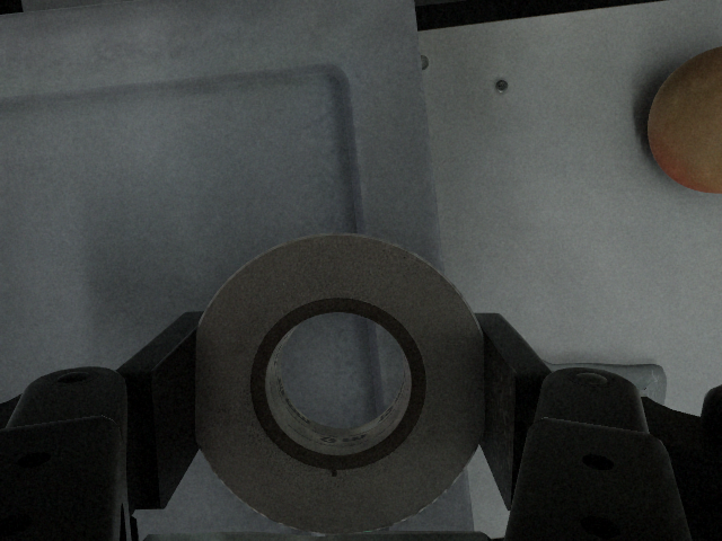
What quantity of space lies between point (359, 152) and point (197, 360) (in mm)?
79

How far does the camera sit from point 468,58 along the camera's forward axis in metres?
0.335

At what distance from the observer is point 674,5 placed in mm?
336

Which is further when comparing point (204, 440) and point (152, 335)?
point (152, 335)

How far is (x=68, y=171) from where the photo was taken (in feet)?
0.529

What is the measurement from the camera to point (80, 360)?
6.28 inches

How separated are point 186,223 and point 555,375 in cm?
11.6

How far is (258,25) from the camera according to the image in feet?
0.526

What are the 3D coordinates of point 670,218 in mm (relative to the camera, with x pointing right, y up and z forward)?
(178, 30, 332)

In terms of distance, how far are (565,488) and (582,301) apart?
1.016ft

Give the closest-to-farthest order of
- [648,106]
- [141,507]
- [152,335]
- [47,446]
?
[47,446] → [141,507] → [152,335] → [648,106]

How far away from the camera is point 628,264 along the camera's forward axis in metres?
0.332

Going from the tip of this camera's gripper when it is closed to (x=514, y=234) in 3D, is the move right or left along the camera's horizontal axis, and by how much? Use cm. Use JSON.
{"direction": "right", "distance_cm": 9.2}

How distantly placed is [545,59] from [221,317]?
0.297m

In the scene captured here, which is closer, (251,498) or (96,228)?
(251,498)

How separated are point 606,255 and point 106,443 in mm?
326

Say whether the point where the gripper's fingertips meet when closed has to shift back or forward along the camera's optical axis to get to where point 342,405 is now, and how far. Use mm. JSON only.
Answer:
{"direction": "forward", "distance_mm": 35}

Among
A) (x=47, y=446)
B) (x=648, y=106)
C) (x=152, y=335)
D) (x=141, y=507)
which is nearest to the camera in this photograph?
(x=47, y=446)

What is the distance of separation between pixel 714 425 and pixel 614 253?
0.285 metres

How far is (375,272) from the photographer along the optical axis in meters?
0.104

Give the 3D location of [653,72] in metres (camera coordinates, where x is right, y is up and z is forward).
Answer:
(0.169, 0.114, 0.335)

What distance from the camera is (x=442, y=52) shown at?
0.335 m

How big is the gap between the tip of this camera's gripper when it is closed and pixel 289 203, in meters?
0.055

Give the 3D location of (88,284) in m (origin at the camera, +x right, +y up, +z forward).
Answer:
(-0.075, -0.004, 0.160)

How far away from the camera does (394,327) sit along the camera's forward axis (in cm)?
10.3

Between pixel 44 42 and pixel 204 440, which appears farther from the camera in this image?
pixel 44 42

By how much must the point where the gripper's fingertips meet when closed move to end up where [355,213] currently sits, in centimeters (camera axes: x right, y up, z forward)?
(0.2, 3.4, 3.7)
